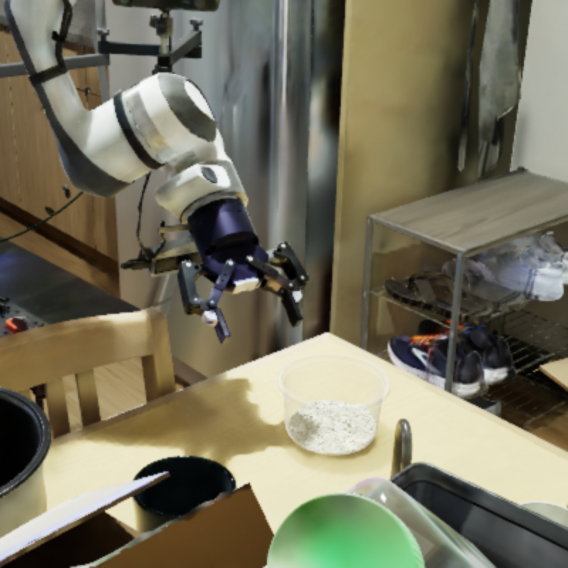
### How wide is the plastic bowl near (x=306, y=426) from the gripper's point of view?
About 4.6 in across.

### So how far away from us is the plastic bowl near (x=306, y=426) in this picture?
44.2 in or so.

